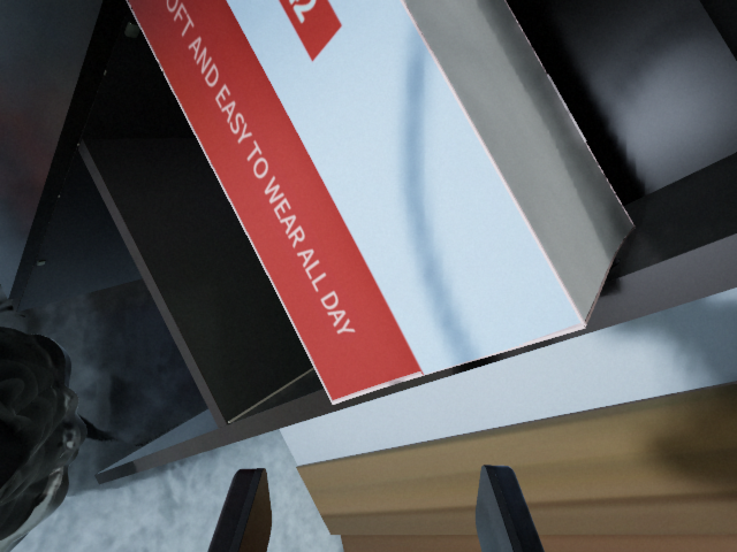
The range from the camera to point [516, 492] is 9 centimetres.
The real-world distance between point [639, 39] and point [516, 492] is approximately 45 centimetres.
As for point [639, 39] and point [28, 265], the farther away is point [28, 265].
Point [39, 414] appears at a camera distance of 54 centimetres.
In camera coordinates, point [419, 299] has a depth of 14 centimetres.
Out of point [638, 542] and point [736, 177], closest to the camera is point [736, 177].
